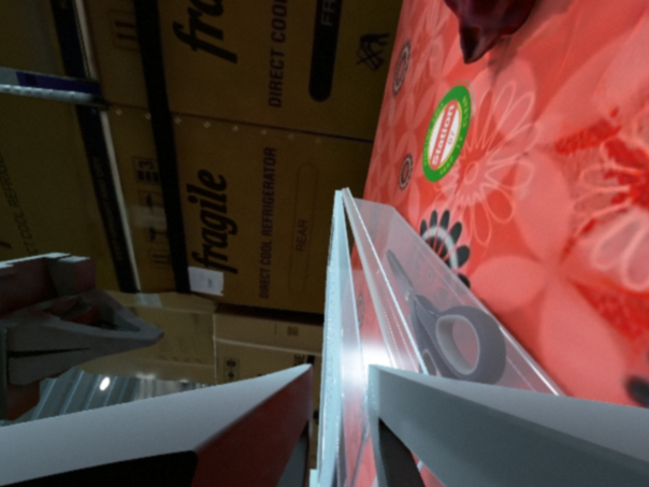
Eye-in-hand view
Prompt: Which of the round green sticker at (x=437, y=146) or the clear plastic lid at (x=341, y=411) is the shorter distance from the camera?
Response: clear plastic lid

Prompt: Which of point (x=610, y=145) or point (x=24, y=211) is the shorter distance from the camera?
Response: point (x=610, y=145)

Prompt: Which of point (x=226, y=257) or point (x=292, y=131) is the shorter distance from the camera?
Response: point (x=292, y=131)

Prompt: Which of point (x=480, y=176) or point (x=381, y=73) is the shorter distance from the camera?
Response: point (x=480, y=176)

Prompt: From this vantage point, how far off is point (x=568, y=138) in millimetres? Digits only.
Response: 106

